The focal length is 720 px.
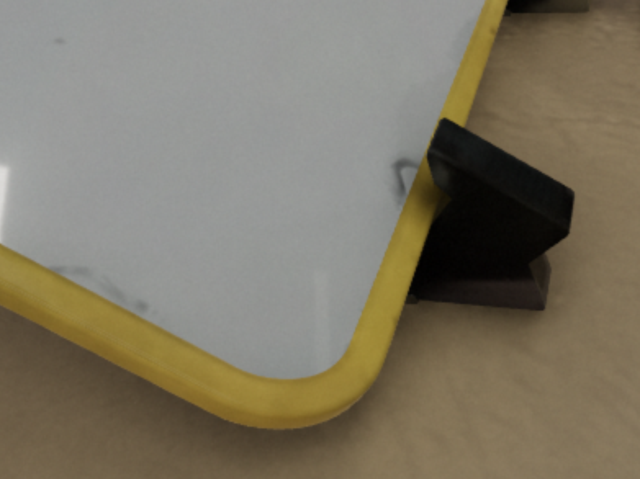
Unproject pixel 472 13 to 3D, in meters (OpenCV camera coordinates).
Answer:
(0.043, -0.064, 0.204)

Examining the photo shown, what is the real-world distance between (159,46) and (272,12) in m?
0.033

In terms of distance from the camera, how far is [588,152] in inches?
7.41

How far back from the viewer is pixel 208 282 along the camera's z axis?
0.115m

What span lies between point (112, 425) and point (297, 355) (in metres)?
0.058

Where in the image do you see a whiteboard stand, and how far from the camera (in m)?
[488, 260], 0.144 m

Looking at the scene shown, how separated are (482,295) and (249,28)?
7.6 cm

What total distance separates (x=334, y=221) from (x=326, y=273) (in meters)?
0.013

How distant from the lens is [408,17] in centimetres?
18.9

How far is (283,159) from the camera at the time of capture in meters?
0.139

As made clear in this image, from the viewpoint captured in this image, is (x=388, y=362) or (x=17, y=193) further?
(x=388, y=362)

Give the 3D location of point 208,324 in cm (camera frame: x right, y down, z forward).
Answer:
(-1.7, 1.3, 11.1)

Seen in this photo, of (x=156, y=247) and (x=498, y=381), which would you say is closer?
(x=156, y=247)

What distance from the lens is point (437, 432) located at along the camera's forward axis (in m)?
0.132

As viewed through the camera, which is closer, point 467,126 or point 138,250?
point 138,250

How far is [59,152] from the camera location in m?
0.120

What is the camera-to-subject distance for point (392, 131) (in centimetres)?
15.7

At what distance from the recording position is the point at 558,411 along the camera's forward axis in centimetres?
13.0
